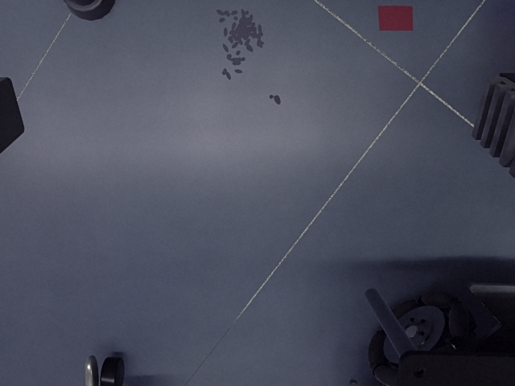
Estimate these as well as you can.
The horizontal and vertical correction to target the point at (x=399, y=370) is 14.4 cm to the right and 35.4 cm down.
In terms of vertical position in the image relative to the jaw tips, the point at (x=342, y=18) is further up.
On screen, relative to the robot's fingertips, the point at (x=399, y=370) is lower.
